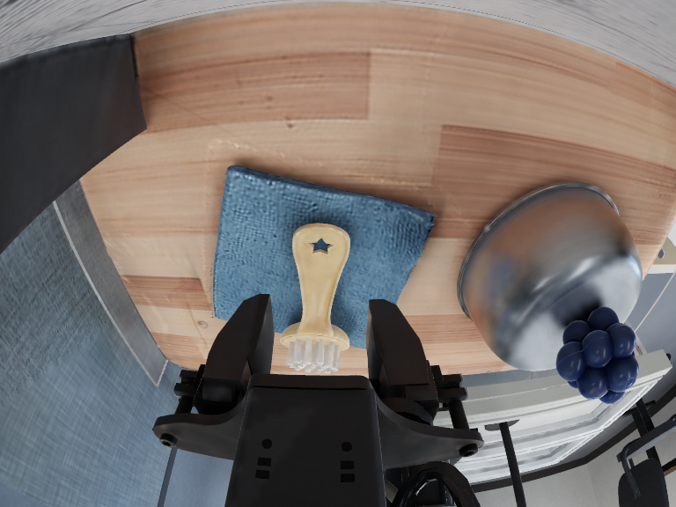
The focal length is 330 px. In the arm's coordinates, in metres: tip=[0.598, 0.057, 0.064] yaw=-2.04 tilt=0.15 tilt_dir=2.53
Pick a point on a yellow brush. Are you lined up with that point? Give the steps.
Yellow brush: at (306, 336)
Where the gripper would land: (324, 267)
Gap right in the image ≈ -0.009 m
Gap up in the image ≈ -0.033 m
Image right, in the arm's axes = (cos(yaw), sin(yaw)) = (cos(-2.04), sin(-2.04)) = (-0.452, -0.892)
Image up, in the arm's axes = (-sin(yaw), cos(yaw)) = (0.892, -0.452)
Move = gap right × image right + gap up × image up = -0.009 × (-0.452, -0.892) + (-0.033) × (0.892, -0.452) = (-0.025, 0.023) m
New position = tip + move = (0.598, 0.057) + (-0.025, 0.023) = (0.573, 0.080) m
Distance to move = √((-0.025)² + 0.023²) = 0.034 m
Lined up (within 0.02 m)? 0.034 ≥ 0.02, so no
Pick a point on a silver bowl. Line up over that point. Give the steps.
Silver bowl: at (540, 233)
Where the gripper would land: (324, 267)
Gap right in the image ≈ 0.100 m
Gap up in the image ≈ 0.035 m
Image right, in the arm's axes = (cos(yaw), sin(yaw)) = (cos(-2.04), sin(-2.04)) = (-0.452, -0.892)
Image up, in the arm's axes = (-sin(yaw), cos(yaw)) = (0.892, -0.452)
Move = gap right × image right + gap up × image up = 0.100 × (-0.452, -0.892) + 0.035 × (0.892, -0.452) = (-0.014, -0.105) m
New position = tip + move = (0.598, 0.057) + (-0.014, -0.105) = (0.584, -0.048) m
Distance to move = √((-0.014)² + (-0.105)²) = 0.106 m
Already lined up (within 0.02 m)? 0.106 ≥ 0.02, so no
